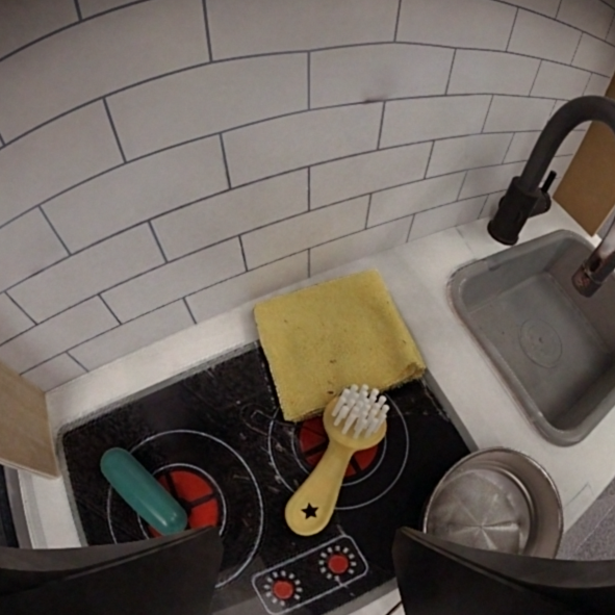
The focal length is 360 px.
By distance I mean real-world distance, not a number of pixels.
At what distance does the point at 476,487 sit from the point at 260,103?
0.850ft

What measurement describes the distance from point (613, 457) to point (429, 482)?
0.575 ft

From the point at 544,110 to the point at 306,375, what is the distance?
314 mm

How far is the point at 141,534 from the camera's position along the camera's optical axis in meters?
0.182

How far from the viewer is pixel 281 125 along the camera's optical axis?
178 millimetres

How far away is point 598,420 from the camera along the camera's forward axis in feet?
0.716

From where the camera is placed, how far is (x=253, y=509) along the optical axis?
0.195 m

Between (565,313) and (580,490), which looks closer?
(580,490)

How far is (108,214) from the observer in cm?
16.9

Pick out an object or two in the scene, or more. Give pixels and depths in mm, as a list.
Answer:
- teal green cylinder (127,469): 185 mm
- yellow towel (304,362): 247 mm
- yellow brush (366,430): 208 mm

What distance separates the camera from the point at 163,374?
0.823 ft

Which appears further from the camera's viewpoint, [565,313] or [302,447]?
[565,313]

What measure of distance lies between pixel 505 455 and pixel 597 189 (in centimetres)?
34.5

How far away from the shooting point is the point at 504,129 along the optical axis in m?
0.251

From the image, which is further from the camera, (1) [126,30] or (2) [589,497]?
(2) [589,497]

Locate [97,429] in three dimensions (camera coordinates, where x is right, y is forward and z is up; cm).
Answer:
(-15.3, 22.1, -8.4)

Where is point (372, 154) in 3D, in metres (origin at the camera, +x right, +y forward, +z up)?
(0.041, 0.222, 0.101)

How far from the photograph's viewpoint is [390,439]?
0.220 metres
